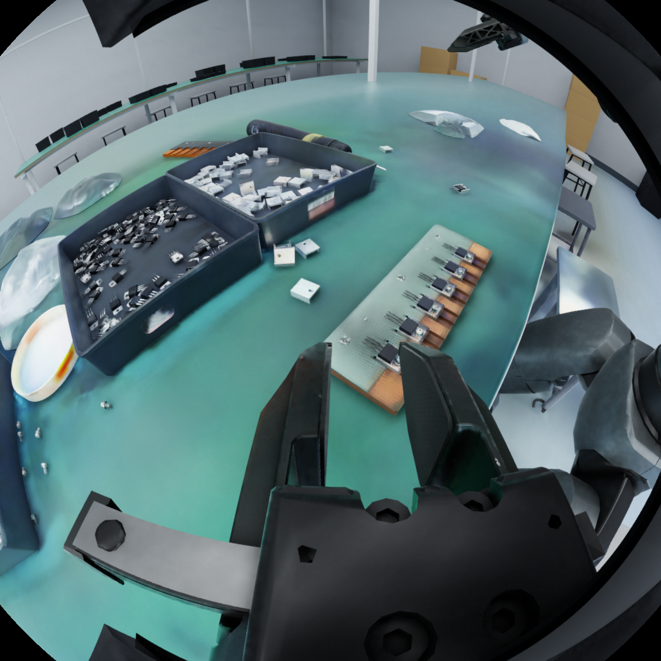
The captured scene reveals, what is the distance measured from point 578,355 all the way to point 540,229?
15.9 cm

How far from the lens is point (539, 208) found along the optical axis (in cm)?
31.3

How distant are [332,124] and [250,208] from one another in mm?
377

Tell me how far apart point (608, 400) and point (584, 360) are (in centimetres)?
10.5

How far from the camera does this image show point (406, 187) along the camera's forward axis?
0.319 meters

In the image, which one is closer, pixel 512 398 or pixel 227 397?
pixel 227 397

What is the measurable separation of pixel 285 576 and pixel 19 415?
12.05 inches

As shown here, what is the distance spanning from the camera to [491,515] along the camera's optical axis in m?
0.023

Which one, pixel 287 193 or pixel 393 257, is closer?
pixel 393 257

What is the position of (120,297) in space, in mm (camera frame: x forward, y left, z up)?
(220, 190, 30)

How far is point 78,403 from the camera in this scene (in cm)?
16.2

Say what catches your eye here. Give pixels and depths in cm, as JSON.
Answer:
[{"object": "clear bag", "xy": [103, 182], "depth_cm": 37.3}]

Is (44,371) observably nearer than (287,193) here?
Yes

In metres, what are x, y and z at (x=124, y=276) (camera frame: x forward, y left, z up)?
(0.236, 0.200, 0.052)

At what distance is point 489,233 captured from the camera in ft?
0.881

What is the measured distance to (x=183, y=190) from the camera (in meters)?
0.282

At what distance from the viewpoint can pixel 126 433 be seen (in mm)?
153

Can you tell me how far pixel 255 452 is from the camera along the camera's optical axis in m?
0.058
